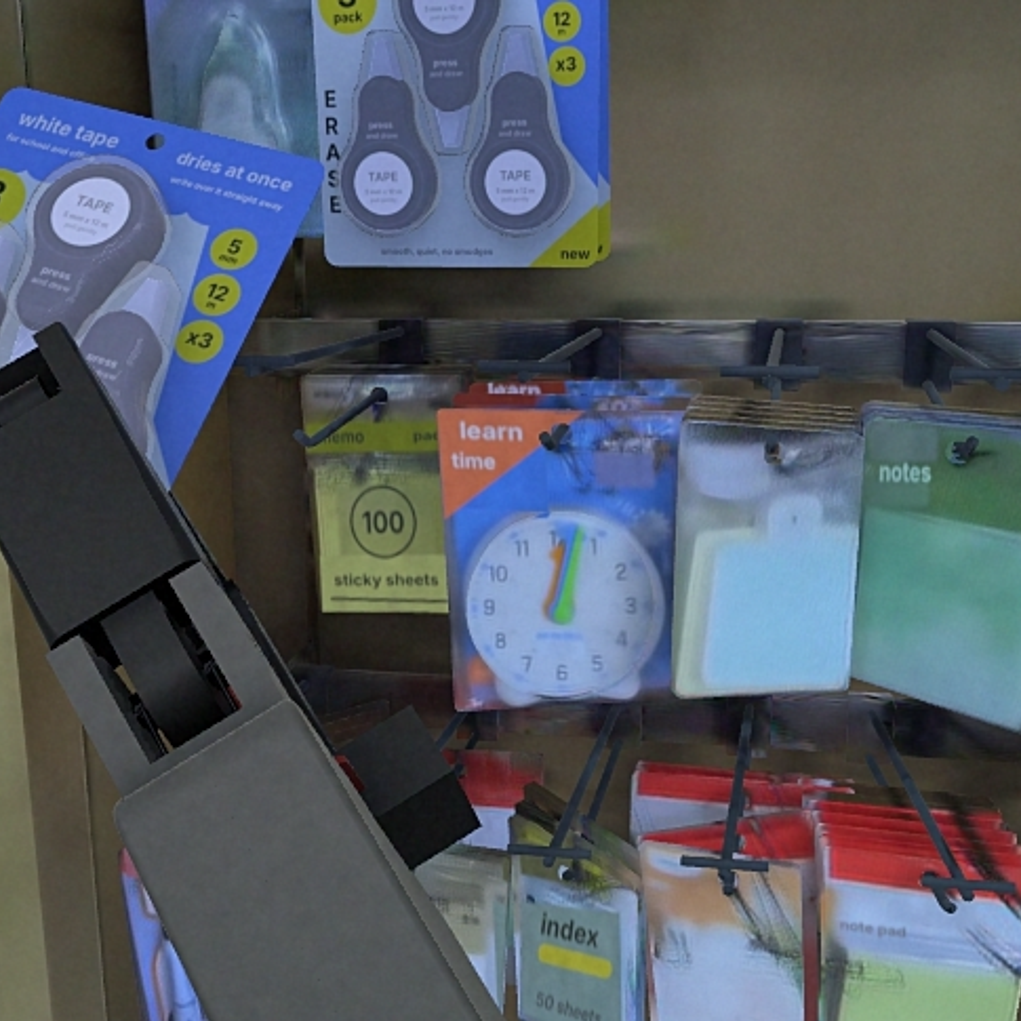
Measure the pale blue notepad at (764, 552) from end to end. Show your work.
Actual span ≈ 11.7 cm
Endpoints: (755, 694), (773, 425)
Span in pixels = √((773 - 755)² + (694 - 425)²) = 270 px
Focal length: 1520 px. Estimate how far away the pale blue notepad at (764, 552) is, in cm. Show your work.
Depth = focal length · actual span / span in pixels = 1520 · 11.7 / 270 = 65.9 cm
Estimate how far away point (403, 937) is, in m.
0.288
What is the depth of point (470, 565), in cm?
70.6
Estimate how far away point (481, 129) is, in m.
0.668
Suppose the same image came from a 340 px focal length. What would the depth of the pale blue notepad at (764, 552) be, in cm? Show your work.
Depth = focal length · actual span / span in pixels = 340 · 11.7 / 270 = 14.7 cm
